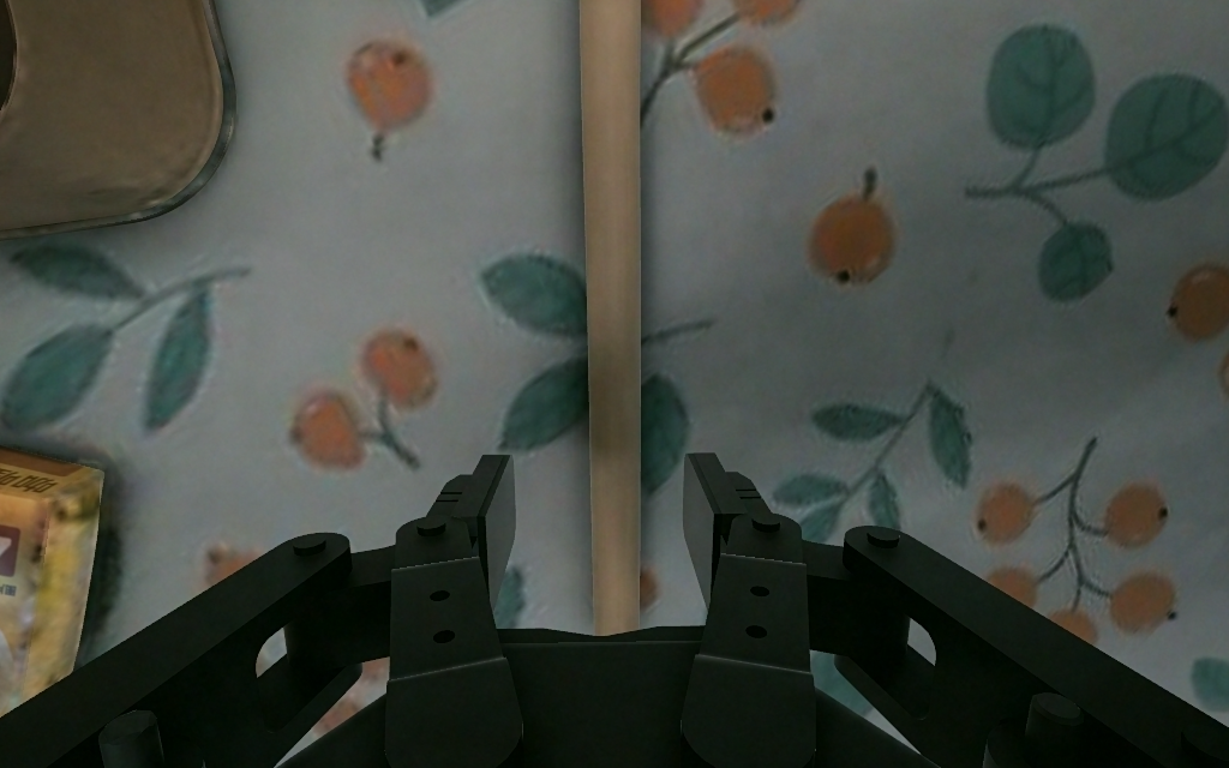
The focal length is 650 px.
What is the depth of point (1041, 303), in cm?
19.7
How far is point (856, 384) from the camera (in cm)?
20.2
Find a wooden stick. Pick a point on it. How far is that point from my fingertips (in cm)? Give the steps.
Where the fingertips would meet: pixel (599, 500), depth ≈ 15.5 cm
Wooden stick: pixel (610, 522), depth ≈ 19.4 cm
Forward = object depth − fingertip depth = 19.4 − 15.5 = 3.9 cm
Right of the fingertips ≈ 0.2 cm
Down from the fingertips ≈ 1.4 cm
Distance = √(forward² + right² + down²) = √(3.9² + 0.2² + 1.4²) = 4.1 cm
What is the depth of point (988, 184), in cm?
18.8
